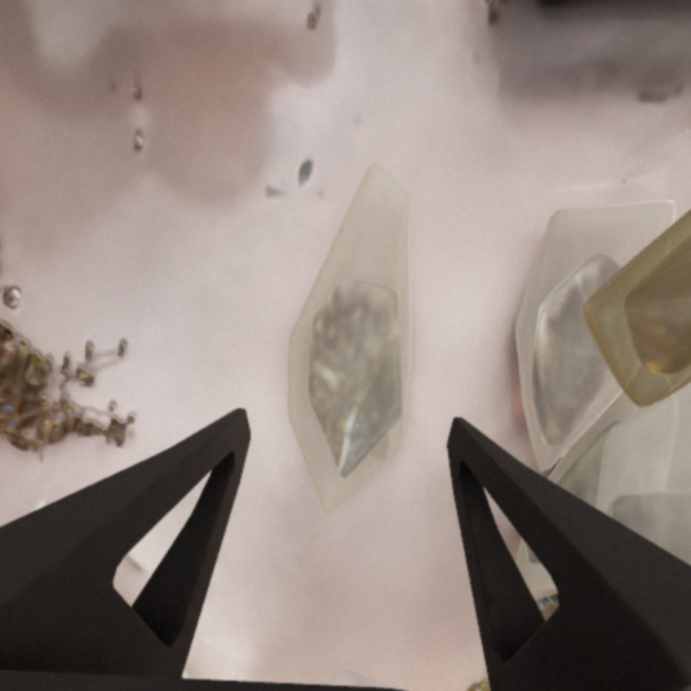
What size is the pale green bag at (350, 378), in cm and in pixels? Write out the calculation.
Physical span ≈ 14.4 cm
Opposite edges: (350, 206), (350, 495)
Apparent span = 495 - 206 = 289 px
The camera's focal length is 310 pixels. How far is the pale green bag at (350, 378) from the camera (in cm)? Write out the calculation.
Depth = focal length × physical span / apparent span = 310 × 14.4 / 289 = 15.4 cm
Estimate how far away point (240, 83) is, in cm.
16.8
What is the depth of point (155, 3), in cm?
16.6
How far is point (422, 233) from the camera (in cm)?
17.3
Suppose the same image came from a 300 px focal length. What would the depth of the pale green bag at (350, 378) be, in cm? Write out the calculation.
Depth = focal length × physical span / apparent span = 300 × 14.4 / 289 = 14.9 cm
